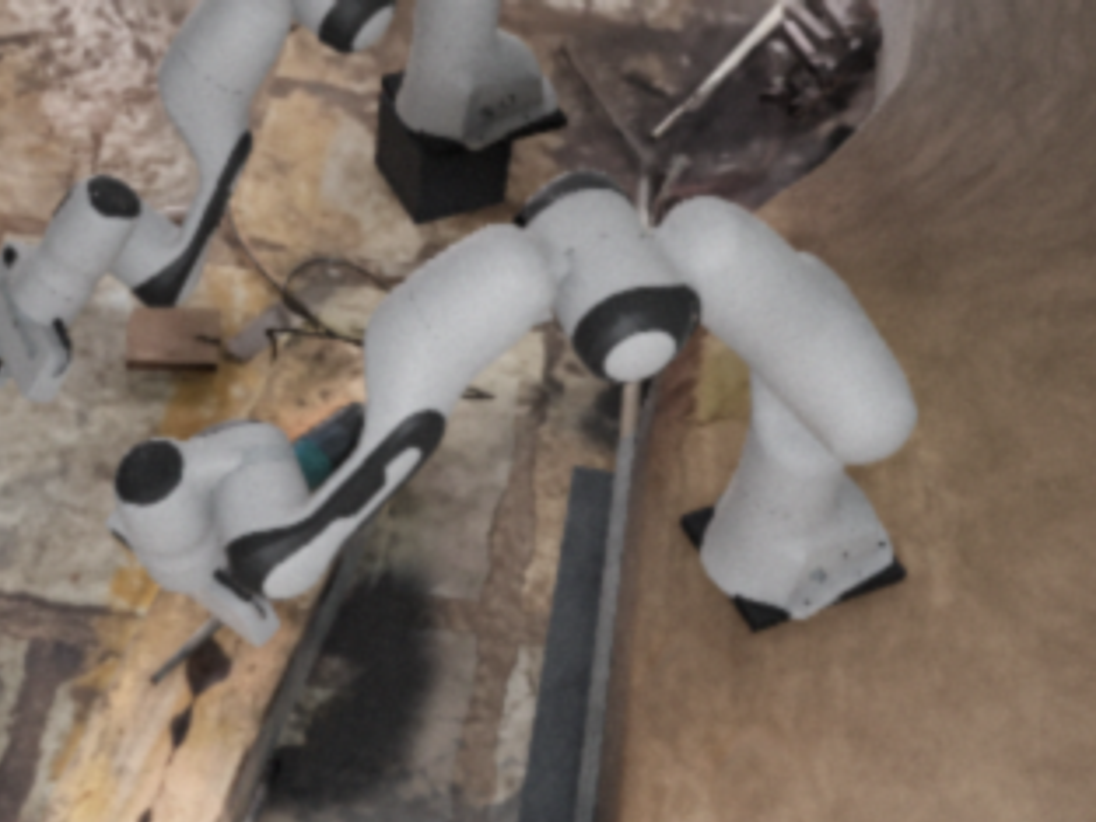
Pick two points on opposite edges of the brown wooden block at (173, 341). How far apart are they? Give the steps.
Actual span ≈ 12.2 cm
Edges: (126, 341), (220, 341)
Span in the image = 220 - 126 = 94 px
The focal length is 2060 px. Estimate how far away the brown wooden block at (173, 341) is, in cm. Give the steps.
Depth = focal length * actual span / span in the image = 2060 * 12.2 / 94 = 267.4 cm
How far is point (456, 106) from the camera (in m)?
2.747
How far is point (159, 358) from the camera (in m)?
2.654
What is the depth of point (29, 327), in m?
2.440
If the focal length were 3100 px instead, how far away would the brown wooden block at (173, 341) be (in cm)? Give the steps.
Depth = focal length * actual span / span in the image = 3100 * 12.2 / 94 = 402.3 cm
